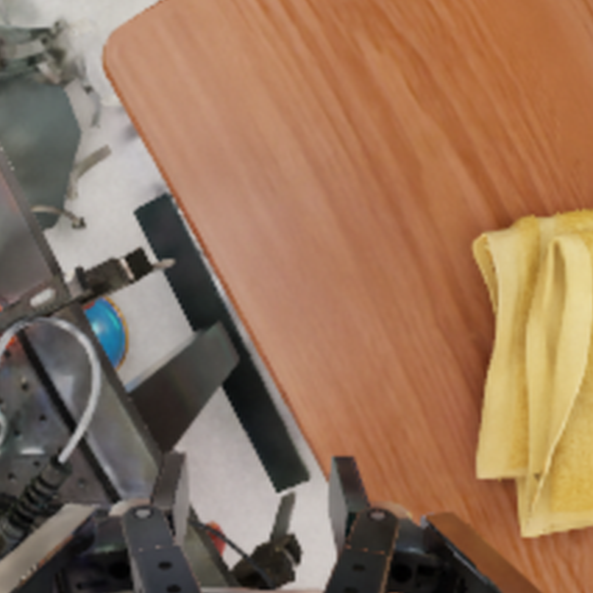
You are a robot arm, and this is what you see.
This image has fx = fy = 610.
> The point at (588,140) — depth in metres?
~0.298 m
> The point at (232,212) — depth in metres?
~0.320 m
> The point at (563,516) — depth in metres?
~0.302 m
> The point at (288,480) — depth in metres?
~1.074 m
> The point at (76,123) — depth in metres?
~1.027 m
